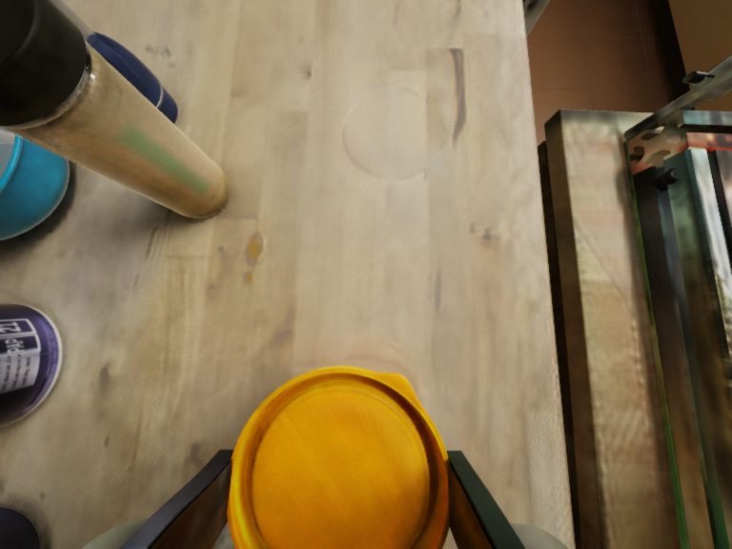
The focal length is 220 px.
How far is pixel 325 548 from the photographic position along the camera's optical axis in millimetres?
77

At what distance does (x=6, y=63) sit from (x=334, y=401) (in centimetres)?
14.8

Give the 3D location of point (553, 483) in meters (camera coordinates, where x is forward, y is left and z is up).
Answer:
(0.148, -0.127, -0.142)

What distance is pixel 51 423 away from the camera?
14.8 centimetres

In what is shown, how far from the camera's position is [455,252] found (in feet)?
0.553

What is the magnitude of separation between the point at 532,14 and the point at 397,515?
70.7 cm

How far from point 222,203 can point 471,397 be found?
23.2 centimetres

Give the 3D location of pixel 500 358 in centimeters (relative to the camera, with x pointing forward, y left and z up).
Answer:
(15.8, -9.8, -6.1)

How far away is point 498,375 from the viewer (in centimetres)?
15.7

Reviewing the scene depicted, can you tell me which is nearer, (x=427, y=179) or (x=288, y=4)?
(x=427, y=179)

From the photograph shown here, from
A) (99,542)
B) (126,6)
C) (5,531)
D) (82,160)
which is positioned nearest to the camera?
(99,542)

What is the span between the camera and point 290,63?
18.9 centimetres

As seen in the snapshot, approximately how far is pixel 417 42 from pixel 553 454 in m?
0.344

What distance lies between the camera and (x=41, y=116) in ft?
0.251

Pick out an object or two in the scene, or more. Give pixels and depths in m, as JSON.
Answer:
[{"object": "spice jar", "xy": [135, 150], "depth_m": 0.104}]

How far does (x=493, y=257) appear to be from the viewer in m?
0.168

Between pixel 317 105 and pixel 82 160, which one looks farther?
pixel 317 105

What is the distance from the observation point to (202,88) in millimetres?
184
